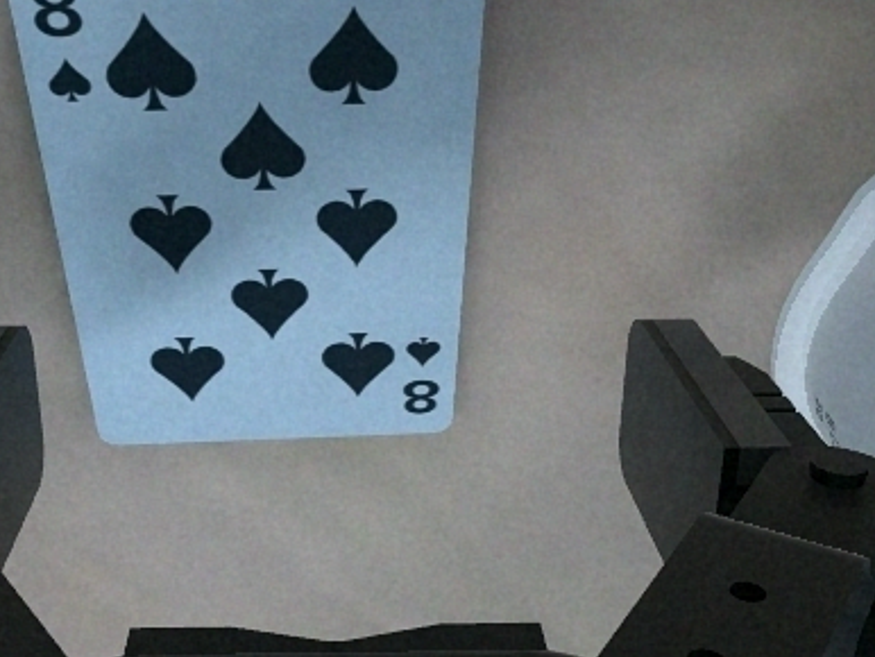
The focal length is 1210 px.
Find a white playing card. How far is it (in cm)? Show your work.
Position in the image: (338, 69)
Edges: (48, 191), (471, 182)
Apparent span = √((471 - 48)² + (191 - 182)²) = 423 px
True span ≈ 5.7 cm
Depth = focal length · true span / apparent span = 1210 · 5.7 / 423 = 16.3 cm
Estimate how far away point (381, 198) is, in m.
0.17
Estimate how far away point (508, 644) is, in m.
0.09
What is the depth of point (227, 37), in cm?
14.9
